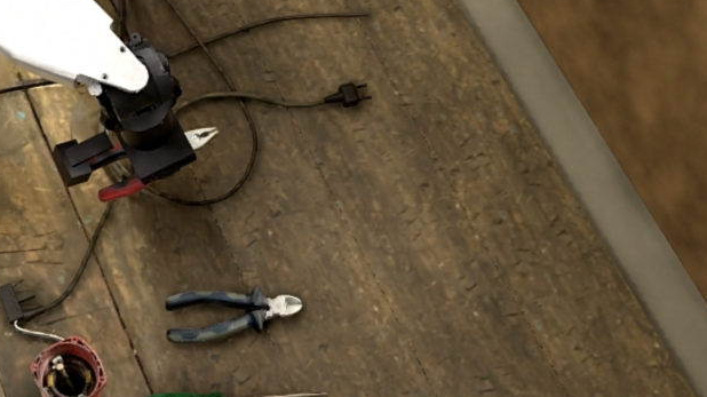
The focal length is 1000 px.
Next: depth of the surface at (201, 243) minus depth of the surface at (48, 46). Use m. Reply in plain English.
Roughly 0.32 meters farther from the camera.
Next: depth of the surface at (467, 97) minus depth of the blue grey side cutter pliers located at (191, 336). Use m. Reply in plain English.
Roughly 0.23 meters farther from the camera.
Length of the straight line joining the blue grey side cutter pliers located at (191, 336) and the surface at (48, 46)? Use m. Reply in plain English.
I get 0.40 meters.
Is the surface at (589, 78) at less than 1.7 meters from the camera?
Yep.
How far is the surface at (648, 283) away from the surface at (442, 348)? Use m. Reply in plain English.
Looks like 0.29 meters.
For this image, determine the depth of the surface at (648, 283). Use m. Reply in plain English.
About 1.30 meters from the camera.
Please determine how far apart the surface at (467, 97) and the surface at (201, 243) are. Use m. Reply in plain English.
About 0.42 meters, straight-line.
